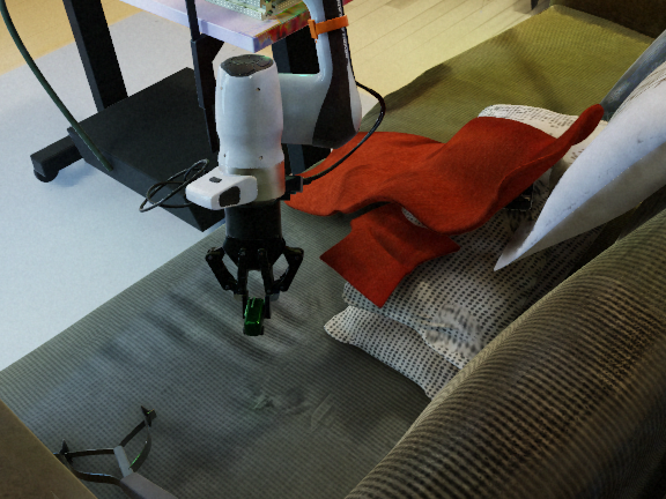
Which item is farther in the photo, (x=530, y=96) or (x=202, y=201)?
(x=530, y=96)

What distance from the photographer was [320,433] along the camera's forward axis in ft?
3.525

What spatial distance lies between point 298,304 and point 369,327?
14.3 centimetres

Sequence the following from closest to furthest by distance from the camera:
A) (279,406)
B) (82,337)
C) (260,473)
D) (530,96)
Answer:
(260,473) → (279,406) → (82,337) → (530,96)

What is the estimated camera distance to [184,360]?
1184 millimetres

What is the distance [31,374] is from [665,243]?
89.5 centimetres

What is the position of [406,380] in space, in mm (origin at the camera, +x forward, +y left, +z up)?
(1145, -103, -185)

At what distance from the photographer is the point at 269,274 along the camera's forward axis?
3.635ft

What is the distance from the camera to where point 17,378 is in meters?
1.166

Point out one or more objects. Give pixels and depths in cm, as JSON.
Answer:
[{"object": "red blanket", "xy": [386, 239], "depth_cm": 114.4}, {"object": "reaching aid", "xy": [128, 485], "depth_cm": 84.0}, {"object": "white pillow", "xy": [665, 110], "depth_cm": 84.4}, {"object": "green toy", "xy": [253, 306], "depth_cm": 112.7}]

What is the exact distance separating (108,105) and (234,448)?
5.146 ft

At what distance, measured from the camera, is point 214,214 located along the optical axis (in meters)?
1.986

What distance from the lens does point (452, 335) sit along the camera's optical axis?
3.504 feet

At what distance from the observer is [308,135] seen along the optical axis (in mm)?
1088

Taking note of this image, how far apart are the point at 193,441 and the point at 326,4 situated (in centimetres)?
60.3

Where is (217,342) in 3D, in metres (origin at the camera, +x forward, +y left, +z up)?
(1.210, 0.173, -0.140)

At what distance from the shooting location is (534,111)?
1.395 meters

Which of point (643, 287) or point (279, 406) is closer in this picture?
point (643, 287)
